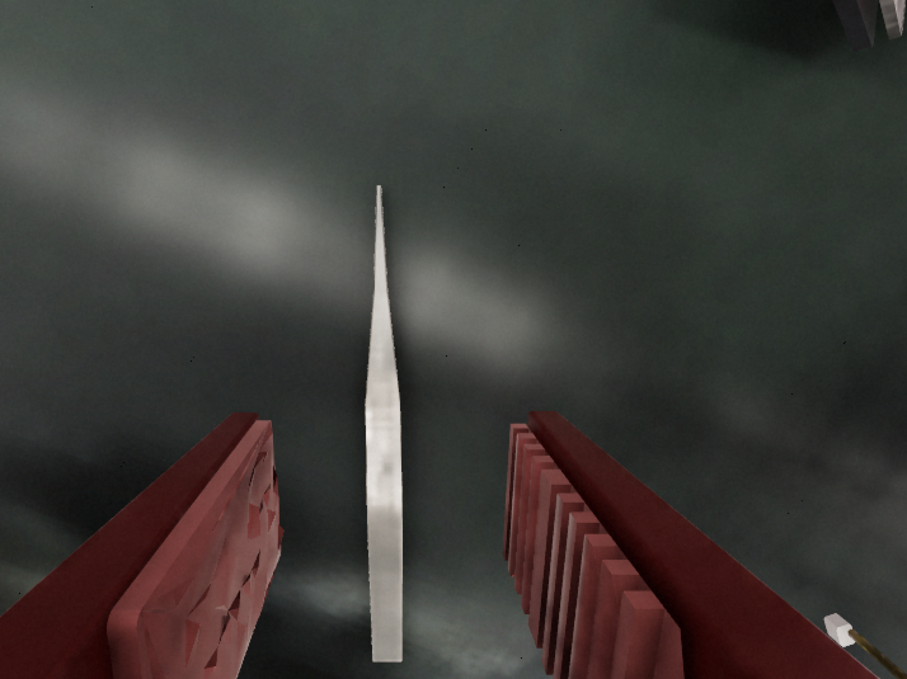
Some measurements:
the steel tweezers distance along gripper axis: 55 mm
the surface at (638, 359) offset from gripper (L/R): Right by 59 mm
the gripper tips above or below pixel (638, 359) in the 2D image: Below
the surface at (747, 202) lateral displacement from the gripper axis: Right by 78 mm
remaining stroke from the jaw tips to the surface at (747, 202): 59 mm
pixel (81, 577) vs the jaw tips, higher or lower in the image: Lower
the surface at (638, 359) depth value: 132 mm
